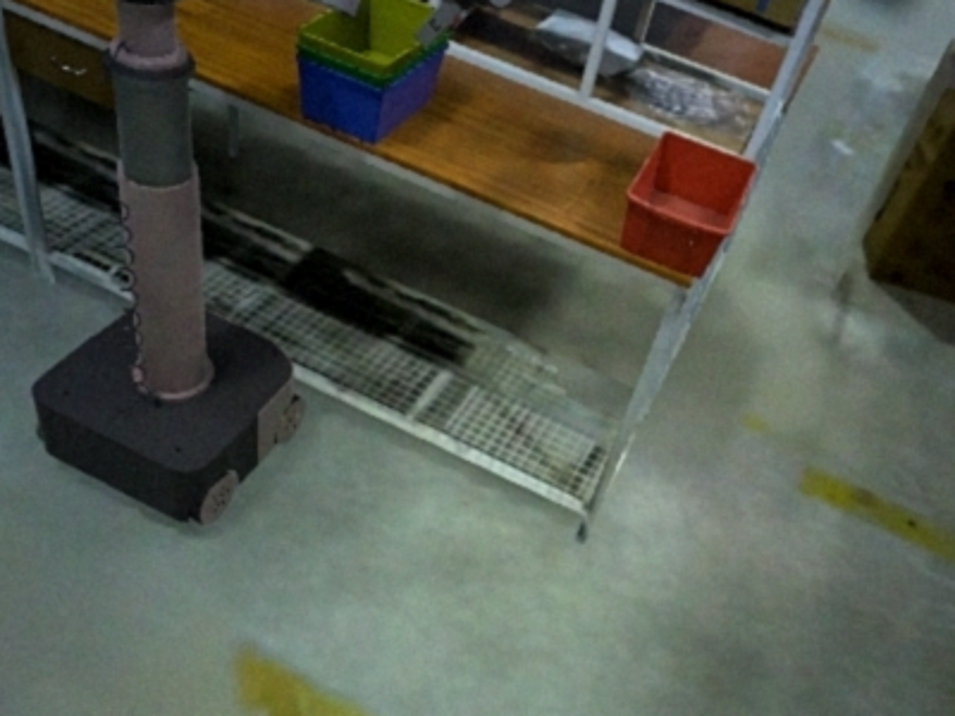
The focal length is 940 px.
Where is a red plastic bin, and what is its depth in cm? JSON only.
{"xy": [664, 213], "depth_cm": 183.2}
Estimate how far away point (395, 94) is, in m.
2.02
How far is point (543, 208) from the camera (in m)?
2.02
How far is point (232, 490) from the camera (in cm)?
237.4
